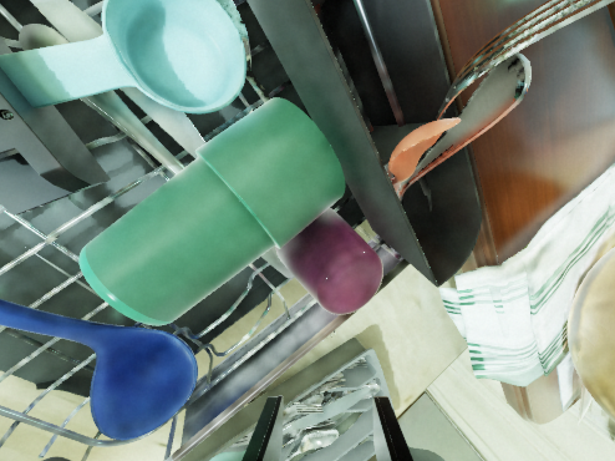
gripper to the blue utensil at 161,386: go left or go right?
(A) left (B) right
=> (A) left
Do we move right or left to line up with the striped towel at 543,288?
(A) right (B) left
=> (A) right
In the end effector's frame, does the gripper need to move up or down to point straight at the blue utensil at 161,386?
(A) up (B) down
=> (B) down
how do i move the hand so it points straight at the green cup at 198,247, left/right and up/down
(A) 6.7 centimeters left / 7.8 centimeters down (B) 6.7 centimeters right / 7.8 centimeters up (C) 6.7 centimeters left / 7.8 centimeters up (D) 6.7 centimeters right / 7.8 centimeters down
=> (C) 6.7 centimeters left / 7.8 centimeters up
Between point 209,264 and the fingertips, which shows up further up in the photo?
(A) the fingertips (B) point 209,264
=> (B) point 209,264
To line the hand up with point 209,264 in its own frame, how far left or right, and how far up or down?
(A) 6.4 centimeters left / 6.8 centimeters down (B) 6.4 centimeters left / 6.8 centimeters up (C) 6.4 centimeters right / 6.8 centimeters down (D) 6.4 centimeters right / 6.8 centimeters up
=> (B) 6.4 centimeters left / 6.8 centimeters up
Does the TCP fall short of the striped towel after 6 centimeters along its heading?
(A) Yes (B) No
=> (A) Yes
